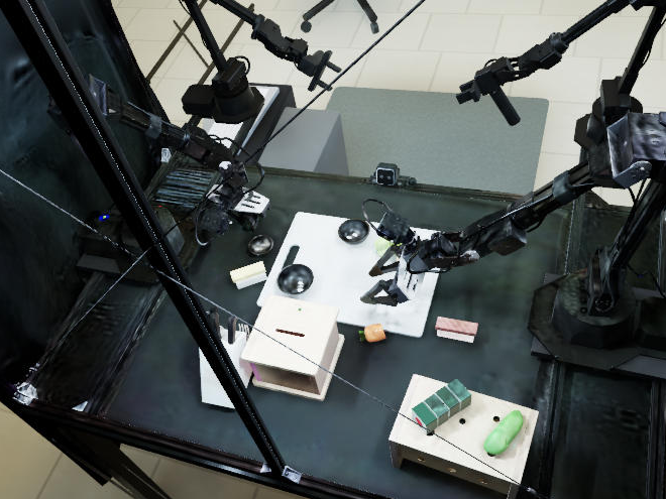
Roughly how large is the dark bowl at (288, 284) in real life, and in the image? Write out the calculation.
True size: about 8.1 cm
Edges: (276, 279), (313, 279)
Apparent size = 313 - 276 = 37 px
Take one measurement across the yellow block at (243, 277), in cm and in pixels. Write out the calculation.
True size: about 7.7 cm
Edges: (232, 281), (265, 270)
Apparent size = sqrt((265 - 232)^2 + (281 - 270)^2) = 35 px
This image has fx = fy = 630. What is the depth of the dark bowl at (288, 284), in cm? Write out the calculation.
Distance from the camera = focal length * true size / apparent size = 630 * 8.1 / 37 = 137.9 cm
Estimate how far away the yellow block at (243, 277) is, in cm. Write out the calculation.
Distance from the camera = focal length * true size / apparent size = 630 * 7.7 / 35 = 138.6 cm
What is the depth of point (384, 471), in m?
1.115
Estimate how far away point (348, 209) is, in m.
1.494
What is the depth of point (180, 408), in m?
1.266
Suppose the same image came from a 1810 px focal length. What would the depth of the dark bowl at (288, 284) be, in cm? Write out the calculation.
Distance from the camera = focal length * true size / apparent size = 1810 * 8.1 / 37 = 396.2 cm
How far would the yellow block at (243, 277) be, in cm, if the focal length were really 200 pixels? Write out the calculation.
Distance from the camera = focal length * true size / apparent size = 200 * 7.7 / 35 = 44.0 cm
